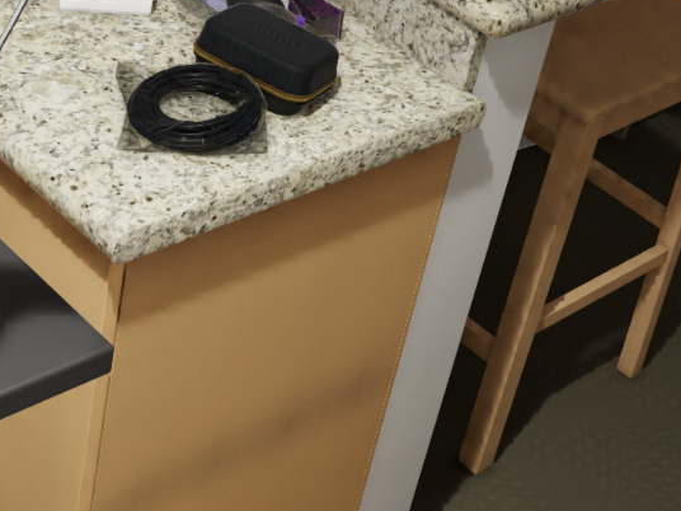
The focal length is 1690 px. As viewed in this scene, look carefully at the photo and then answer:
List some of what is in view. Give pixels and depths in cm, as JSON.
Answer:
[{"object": "black zippered case", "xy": [301, 71], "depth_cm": 168.4}, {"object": "coiled cable", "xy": [202, 112], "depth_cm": 165.0}, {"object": "wooden chair", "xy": [644, 42], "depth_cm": 237.1}]

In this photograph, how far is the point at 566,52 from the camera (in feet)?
7.562

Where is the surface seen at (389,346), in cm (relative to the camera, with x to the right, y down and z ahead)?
(5.9, 10.9, 203.1)

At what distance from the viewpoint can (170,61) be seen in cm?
176.3

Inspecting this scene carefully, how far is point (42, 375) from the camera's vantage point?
4.093 feet

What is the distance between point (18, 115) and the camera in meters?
1.634

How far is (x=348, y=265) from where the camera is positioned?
6.104ft

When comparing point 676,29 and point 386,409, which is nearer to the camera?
point 386,409

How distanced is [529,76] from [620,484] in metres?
0.957

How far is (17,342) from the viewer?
127.0cm

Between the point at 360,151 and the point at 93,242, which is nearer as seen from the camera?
the point at 93,242

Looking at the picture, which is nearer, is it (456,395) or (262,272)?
(262,272)

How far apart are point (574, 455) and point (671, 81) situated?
672mm

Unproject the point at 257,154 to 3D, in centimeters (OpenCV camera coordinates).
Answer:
(-8.1, -9.9, 165.7)

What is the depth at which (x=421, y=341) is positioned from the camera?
2.085 meters

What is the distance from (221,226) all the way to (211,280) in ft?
0.220

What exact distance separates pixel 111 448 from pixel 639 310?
127.9 cm

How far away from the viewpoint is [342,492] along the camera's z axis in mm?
2163
